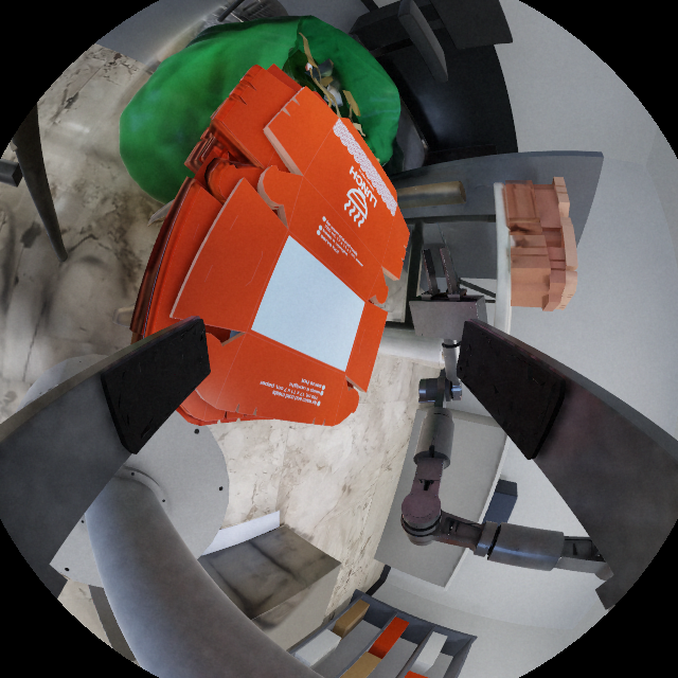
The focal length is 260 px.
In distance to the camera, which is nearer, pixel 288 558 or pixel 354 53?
pixel 354 53

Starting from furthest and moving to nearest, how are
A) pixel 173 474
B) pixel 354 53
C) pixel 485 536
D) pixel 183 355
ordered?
pixel 354 53
pixel 173 474
pixel 485 536
pixel 183 355

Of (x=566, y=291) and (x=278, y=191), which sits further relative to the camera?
(x=566, y=291)

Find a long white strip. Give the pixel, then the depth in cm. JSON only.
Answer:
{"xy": [242, 530], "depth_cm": 84.7}

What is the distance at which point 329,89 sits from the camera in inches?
24.66

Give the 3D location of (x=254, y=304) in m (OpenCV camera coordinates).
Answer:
(-0.078, -0.032, 0.236)

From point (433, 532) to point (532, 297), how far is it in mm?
747

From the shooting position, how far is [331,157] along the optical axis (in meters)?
0.288

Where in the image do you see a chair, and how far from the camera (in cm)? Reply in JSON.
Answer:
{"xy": [434, 56], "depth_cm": 67.7}

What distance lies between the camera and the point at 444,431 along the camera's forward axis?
1.491 feet

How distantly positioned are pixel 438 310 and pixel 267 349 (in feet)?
1.241

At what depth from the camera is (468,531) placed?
33.0 cm

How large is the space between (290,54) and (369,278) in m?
0.801

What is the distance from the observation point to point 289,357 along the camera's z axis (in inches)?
11.02

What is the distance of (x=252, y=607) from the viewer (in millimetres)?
508

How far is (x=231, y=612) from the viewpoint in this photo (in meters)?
0.156

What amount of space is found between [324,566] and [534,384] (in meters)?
1.199

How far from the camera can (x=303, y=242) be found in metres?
0.275

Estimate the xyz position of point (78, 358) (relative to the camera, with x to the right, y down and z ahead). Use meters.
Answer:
(-0.550, 0.041, 0.365)
